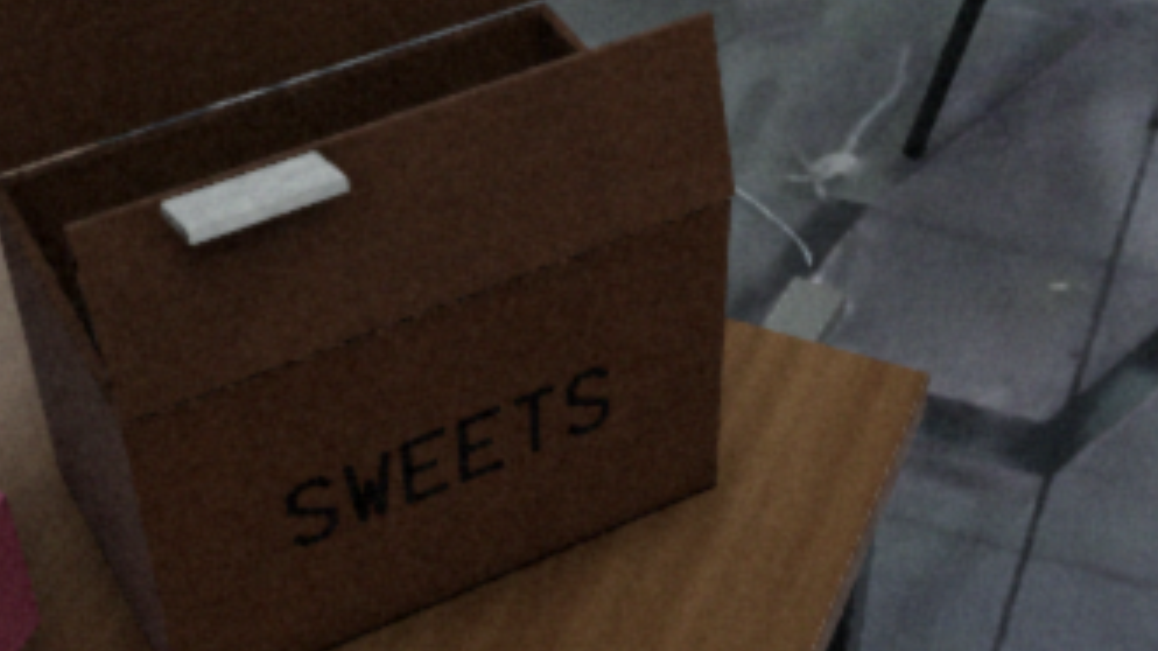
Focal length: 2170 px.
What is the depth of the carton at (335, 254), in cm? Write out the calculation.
Physical size ~ 20.7 cm
Edge pixels: (31, 369), (723, 108)
Apparent size = sqrt((723 - 31)**2 + (369 - 108)**2) = 740 px
Depth = focal length * physical size / apparent size = 2170 * 20.7 / 740 = 60.7 cm
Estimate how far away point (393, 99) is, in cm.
65.0
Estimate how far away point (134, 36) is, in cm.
59.7
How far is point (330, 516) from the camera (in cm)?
59.0
